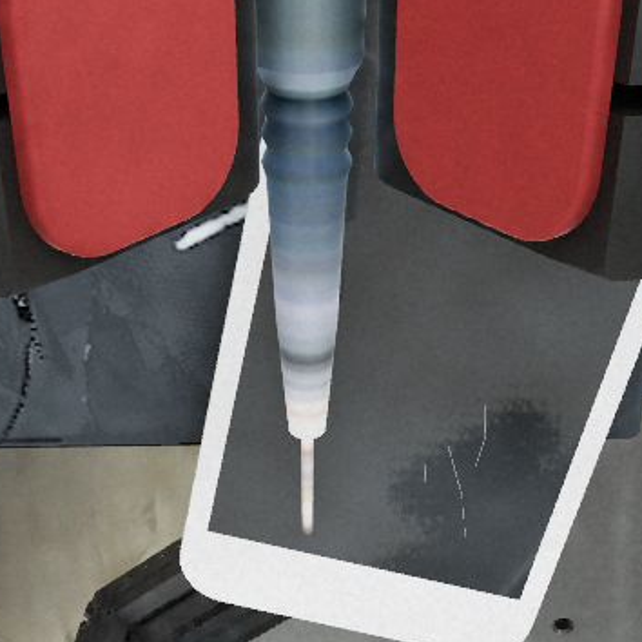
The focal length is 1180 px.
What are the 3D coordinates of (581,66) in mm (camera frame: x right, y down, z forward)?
(25, -24, 113)

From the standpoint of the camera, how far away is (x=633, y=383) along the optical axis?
9.22 inches

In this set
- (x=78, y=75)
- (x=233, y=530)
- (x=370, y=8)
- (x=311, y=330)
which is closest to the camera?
(x=78, y=75)

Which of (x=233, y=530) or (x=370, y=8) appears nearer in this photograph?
(x=370, y=8)

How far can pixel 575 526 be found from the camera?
0.65m

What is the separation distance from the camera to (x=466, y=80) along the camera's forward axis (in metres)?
0.13

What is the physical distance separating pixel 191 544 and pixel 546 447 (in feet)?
0.26

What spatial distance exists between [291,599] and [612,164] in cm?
16.1

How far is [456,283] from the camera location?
22.1cm

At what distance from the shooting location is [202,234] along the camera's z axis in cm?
22.8

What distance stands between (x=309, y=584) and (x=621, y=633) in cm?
48.2

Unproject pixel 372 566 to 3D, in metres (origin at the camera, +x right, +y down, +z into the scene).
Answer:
(0.011, 0.052, 0.249)

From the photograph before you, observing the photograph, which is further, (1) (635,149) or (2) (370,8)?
(2) (370,8)

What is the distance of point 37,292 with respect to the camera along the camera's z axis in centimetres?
23.5

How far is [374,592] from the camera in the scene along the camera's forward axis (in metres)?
0.25

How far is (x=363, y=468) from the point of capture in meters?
0.24

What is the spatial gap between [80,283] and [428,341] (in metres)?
0.07

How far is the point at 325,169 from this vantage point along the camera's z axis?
15.6 cm

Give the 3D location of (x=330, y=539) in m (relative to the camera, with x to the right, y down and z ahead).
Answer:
(0.002, 0.046, 0.247)

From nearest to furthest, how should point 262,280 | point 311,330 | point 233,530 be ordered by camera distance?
point 311,330, point 262,280, point 233,530

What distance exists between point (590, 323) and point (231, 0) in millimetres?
117

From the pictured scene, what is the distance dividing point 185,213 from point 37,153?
2.3cm
